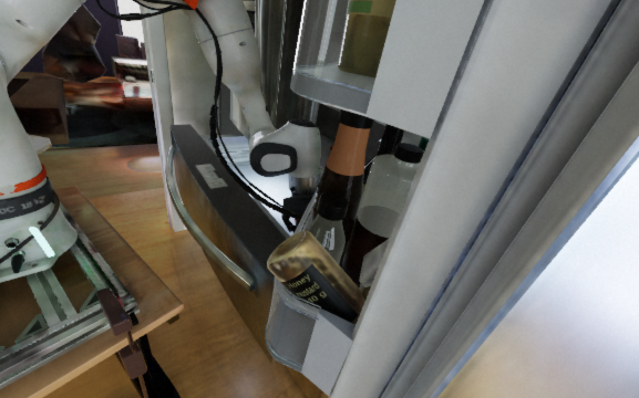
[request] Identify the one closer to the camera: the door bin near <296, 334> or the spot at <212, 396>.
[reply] door bin near <296, 334>
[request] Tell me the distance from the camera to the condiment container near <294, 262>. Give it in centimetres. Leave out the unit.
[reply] 23.5
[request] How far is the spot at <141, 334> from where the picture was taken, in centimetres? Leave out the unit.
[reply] 48.0
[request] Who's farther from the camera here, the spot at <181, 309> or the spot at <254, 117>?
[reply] spot at <254, 117>
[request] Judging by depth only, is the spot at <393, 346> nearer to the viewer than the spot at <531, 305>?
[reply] Nope
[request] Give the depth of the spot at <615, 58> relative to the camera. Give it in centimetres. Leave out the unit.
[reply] 9.8
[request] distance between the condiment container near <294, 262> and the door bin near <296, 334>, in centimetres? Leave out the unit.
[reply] 8.3
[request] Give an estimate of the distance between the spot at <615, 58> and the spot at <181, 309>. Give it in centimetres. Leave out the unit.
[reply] 64.5
